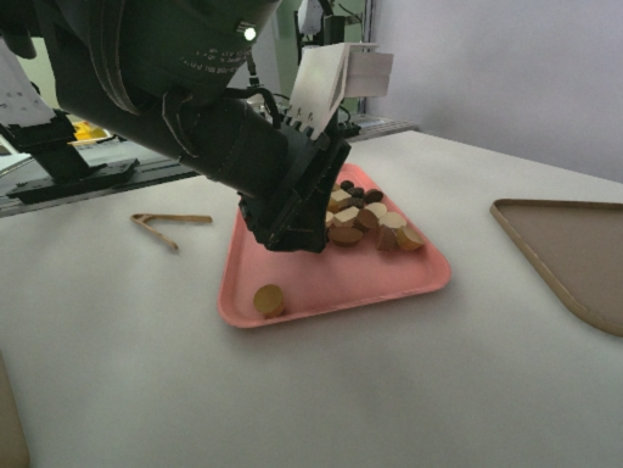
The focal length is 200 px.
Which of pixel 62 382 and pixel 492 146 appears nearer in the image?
pixel 62 382

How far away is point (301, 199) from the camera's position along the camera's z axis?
0.145 metres

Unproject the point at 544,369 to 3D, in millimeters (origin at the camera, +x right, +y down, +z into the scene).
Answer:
(161, 94, 137)

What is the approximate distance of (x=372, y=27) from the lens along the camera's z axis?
0.705m

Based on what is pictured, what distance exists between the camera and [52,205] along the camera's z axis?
0.409m

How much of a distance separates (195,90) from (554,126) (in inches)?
25.80

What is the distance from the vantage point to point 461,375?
13.8 cm

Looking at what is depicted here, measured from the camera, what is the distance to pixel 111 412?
13.6 centimetres

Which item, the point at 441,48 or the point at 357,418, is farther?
the point at 441,48

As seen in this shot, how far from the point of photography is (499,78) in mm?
461

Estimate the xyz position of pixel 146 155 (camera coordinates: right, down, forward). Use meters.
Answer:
(-0.497, -0.237, 0.600)

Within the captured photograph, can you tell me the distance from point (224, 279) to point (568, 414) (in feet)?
0.853

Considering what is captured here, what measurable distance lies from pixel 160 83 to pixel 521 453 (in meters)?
0.249

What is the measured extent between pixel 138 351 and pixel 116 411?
3.9cm

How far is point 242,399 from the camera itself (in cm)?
13.6

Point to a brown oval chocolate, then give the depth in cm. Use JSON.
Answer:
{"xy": [343, 235], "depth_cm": 23.6}

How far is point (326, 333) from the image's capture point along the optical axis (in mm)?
166

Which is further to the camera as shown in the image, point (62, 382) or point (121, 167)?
point (121, 167)
